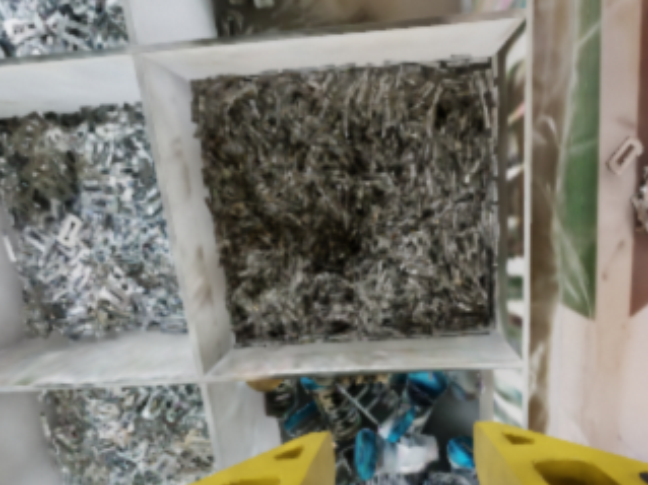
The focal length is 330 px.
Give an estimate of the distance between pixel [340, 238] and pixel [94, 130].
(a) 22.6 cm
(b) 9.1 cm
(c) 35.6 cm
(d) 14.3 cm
(b) 9.1 cm

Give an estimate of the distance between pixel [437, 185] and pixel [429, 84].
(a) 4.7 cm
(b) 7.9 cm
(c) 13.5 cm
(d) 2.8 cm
(d) 2.8 cm

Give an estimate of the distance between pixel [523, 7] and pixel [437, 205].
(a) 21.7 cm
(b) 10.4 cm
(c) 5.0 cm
(c) 5.0 cm

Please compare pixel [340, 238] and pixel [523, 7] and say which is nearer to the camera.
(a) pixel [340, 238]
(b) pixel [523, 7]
(b) pixel [523, 7]

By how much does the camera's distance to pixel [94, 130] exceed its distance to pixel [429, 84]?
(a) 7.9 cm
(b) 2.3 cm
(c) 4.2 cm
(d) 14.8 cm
(c) 4.2 cm

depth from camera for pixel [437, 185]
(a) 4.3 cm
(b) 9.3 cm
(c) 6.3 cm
(b) 9.3 cm

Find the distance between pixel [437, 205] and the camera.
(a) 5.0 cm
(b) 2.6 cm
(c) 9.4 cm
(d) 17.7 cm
(c) 9.4 cm

